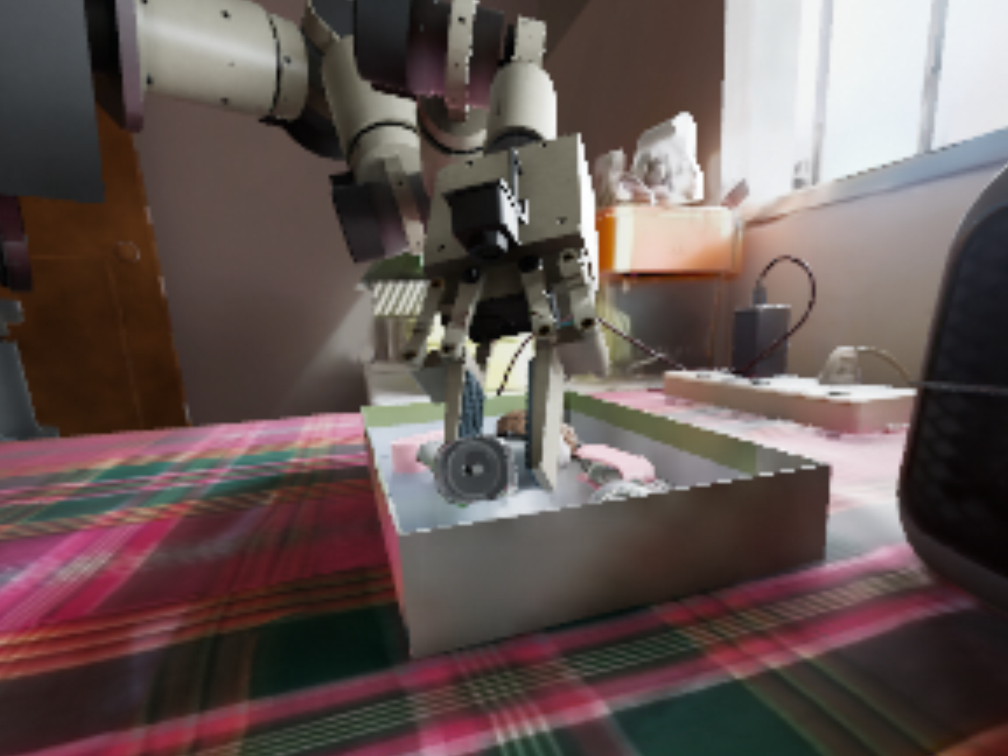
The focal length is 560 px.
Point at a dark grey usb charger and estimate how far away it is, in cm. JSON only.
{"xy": [747, 334], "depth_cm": 53.3}
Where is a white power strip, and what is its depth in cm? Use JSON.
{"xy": [792, 397], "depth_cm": 45.1}
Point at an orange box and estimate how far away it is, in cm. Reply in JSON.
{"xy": [691, 236], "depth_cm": 71.5}
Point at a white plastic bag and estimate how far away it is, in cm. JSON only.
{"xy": [680, 183], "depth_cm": 65.3}
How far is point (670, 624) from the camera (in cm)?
17.0
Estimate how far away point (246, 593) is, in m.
0.199
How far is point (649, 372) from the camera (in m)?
0.787
